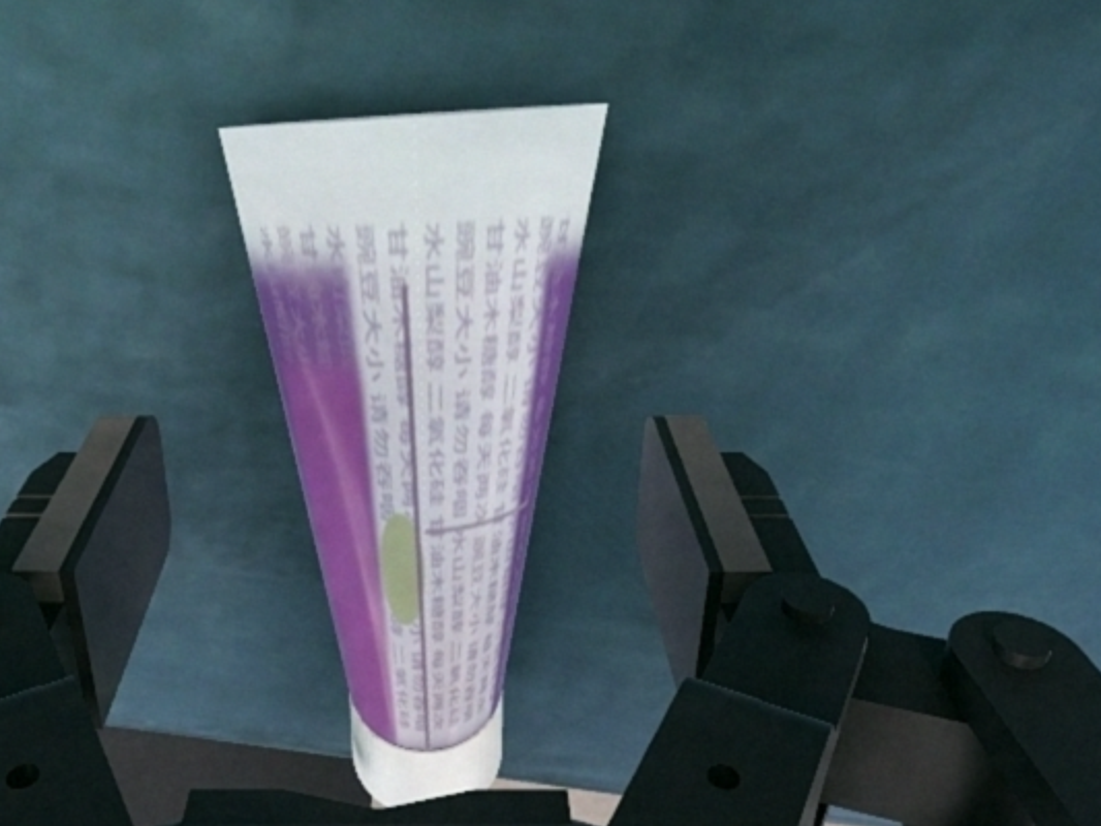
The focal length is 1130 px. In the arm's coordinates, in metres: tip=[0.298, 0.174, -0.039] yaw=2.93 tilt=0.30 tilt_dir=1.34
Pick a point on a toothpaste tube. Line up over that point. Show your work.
Toothpaste tube: pixel (422, 345)
Going straight down, the gripper lands at: (406, 353)
Offset right in the image: about 0.002 m
Offset up in the image: about 0.001 m
Image right, in the arm's axes = (cos(yaw), sin(yaw)) = (cos(2.93), sin(2.93)) = (-0.978, 0.210)
Image up, in the arm's axes = (-sin(yaw), cos(yaw)) = (-0.210, -0.978)
Move = offset right * image right + offset up * image up = 0.002 * (-0.978, 0.210) + 0.001 * (-0.210, -0.978) = (-0.002, -0.001) m
Target = tip + move = (0.298, 0.174) + (-0.002, -0.001) = (0.296, 0.173) m
Length of the move = sqrt((-0.002)^2 + (-0.001)^2) = 0.002 m
Lined up already (within 0.02 m)? 0.002 < 0.02, so yes
